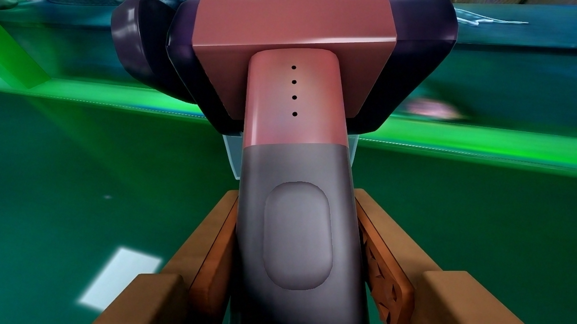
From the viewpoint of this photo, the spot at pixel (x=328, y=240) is 4.0 centimeters away.
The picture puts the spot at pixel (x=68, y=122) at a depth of 29.6 centimeters.
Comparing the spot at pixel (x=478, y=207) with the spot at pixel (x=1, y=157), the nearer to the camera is the spot at pixel (x=478, y=207).
